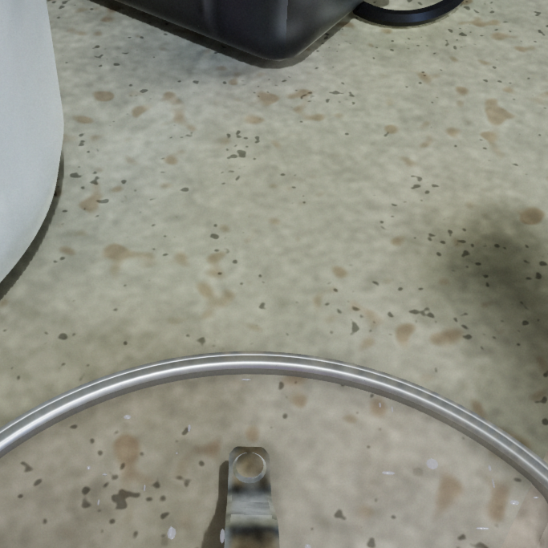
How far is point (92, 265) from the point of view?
299 mm

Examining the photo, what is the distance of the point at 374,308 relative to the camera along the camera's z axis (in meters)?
0.290

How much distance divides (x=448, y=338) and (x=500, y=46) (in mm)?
196

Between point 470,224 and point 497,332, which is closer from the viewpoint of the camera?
point 497,332

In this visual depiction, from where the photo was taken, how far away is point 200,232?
31.3 centimetres

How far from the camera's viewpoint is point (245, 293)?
0.293 metres

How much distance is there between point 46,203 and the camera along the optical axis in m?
0.288

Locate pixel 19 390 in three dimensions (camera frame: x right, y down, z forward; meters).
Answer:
(-0.080, 0.037, 0.261)

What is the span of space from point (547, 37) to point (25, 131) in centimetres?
28.5

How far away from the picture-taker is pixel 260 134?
35.6 centimetres

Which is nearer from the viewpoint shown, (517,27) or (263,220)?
(263,220)

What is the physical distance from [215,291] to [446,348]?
0.082 m

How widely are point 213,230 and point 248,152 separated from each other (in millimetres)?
50

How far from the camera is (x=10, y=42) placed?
0.232 m

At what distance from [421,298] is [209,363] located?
0.081m

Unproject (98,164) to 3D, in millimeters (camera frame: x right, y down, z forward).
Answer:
(-72, -45, 337)

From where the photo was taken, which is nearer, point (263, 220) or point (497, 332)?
point (497, 332)

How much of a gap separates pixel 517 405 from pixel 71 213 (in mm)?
176

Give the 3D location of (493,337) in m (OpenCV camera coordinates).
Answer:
(0.075, 0.022, 0.284)

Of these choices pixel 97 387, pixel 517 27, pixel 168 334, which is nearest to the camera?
pixel 97 387

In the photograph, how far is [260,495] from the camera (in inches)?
8.54

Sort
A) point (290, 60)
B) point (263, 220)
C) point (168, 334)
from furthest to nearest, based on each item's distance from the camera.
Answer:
point (290, 60), point (263, 220), point (168, 334)

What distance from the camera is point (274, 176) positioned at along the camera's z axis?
337mm
